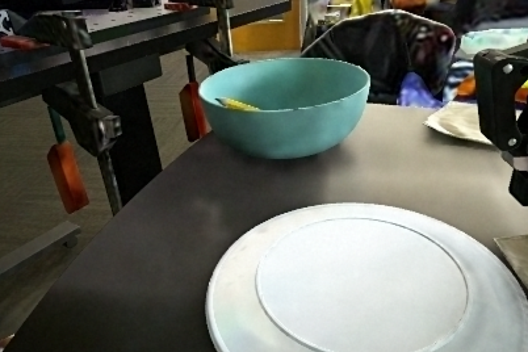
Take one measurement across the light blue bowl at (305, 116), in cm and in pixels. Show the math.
True size ~ 15.1 cm
Edge pixels: (202, 108), (365, 108)
Apparent size = 365 - 202 = 163 px
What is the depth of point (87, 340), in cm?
26.3
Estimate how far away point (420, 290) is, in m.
0.259
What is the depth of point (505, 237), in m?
0.301
